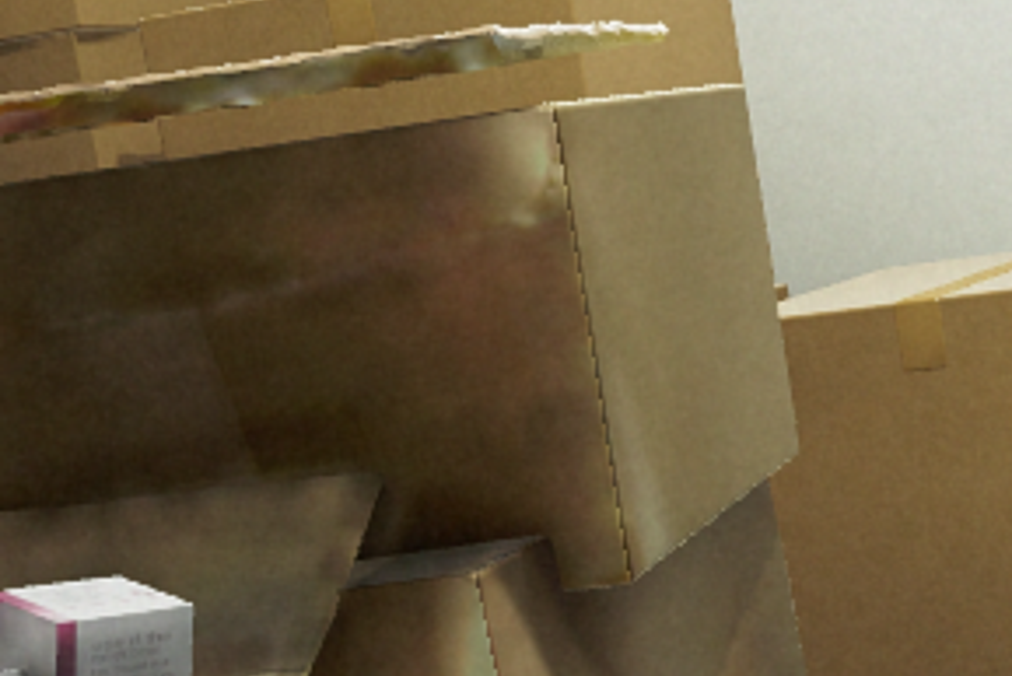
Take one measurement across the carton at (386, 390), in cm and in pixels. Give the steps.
True size ~ 22.3 cm
Edges: (350, 133), (410, 552)
Size in pixels = sqrt((410 - 350)**2 + (552 - 133)**2) = 423 px
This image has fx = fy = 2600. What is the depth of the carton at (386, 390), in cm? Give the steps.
Depth = focal length * true size / size in pixels = 2600 * 22.3 / 423 = 137.1 cm
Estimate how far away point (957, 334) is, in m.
2.467
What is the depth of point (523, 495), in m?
1.376
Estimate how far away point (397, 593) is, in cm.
129.9
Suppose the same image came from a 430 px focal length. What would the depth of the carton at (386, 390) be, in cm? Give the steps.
Depth = focal length * true size / size in pixels = 430 * 22.3 / 423 = 22.7 cm
